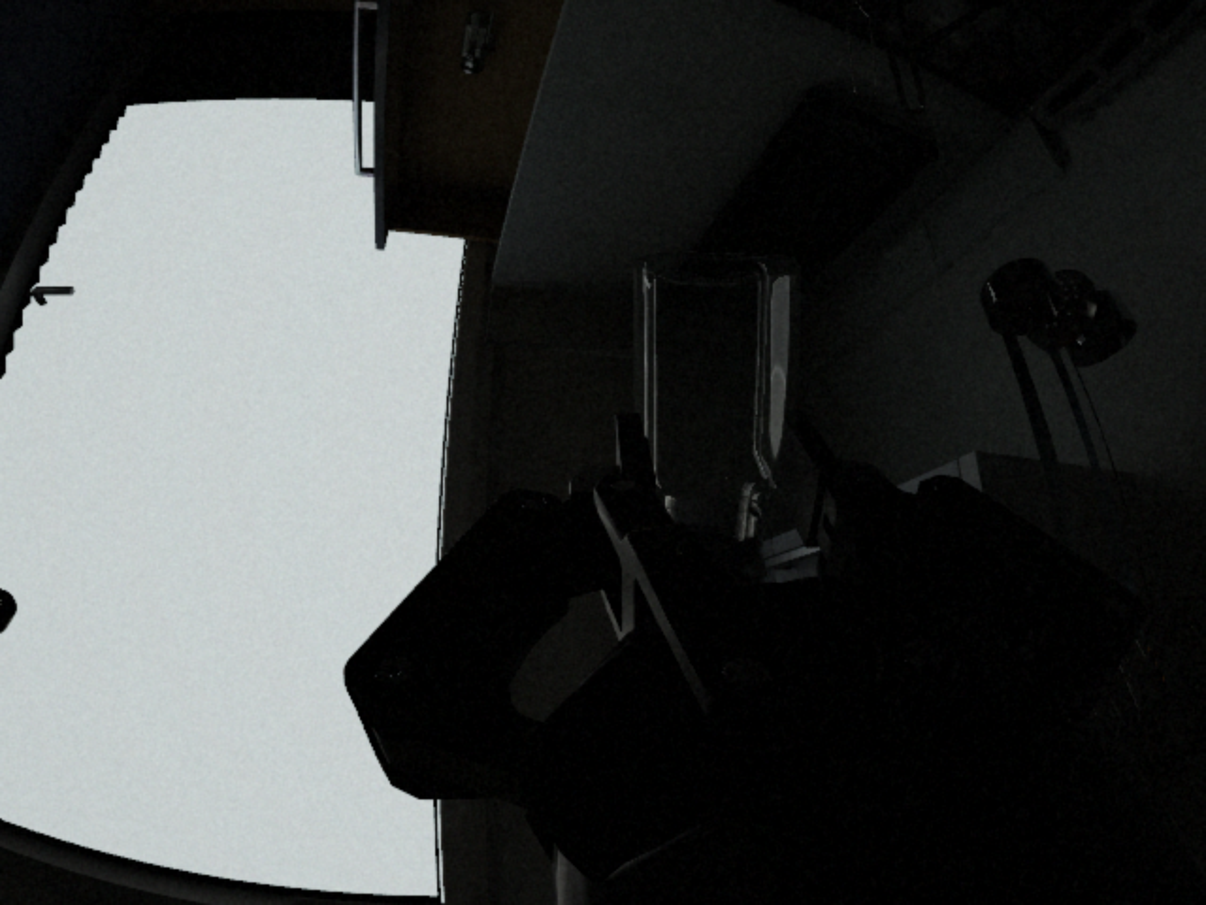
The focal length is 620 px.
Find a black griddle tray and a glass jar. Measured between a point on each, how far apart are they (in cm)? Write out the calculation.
Black griddle tray: at (824, 195), depth ≈ 79.5 cm
Glass jar: at (713, 329), depth ≈ 13.9 cm
Offset across the image ≈ 45.1 cm
Depth offset = 79.5 − 13.9 = 65.6 cm
Distance = √(offset across the image² + depth offset²) = √(45.1² + 65.6²) = 79.6 cm
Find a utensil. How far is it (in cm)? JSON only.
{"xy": [1024, 319], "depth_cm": 39.9}
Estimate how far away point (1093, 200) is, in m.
0.556
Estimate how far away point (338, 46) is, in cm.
129.7
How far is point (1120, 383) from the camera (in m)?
0.538
